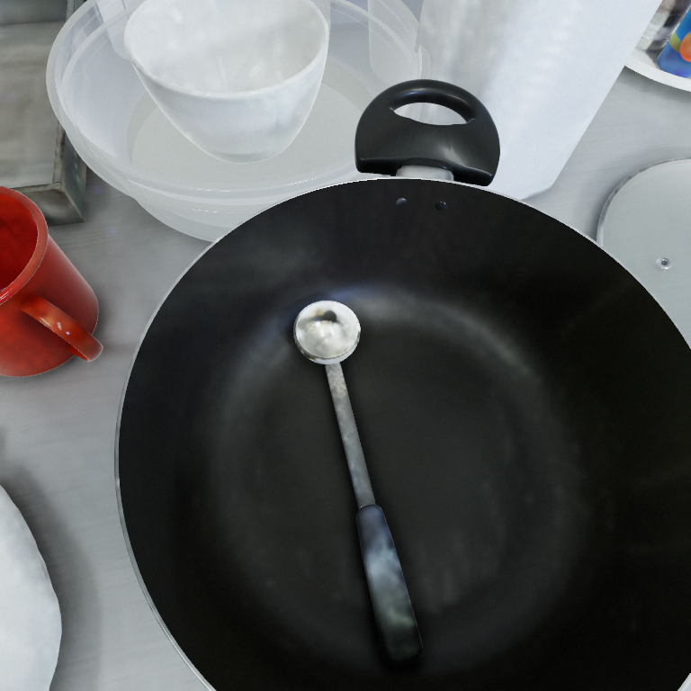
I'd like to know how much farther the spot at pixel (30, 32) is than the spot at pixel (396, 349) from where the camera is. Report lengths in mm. 128
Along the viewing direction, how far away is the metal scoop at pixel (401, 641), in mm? 221
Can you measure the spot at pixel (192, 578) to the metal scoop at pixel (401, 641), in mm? 105
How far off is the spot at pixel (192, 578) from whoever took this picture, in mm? 201
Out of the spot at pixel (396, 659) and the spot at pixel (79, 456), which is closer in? spot at pixel (396, 659)
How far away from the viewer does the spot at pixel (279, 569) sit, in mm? 244
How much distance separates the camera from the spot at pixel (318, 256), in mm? 278
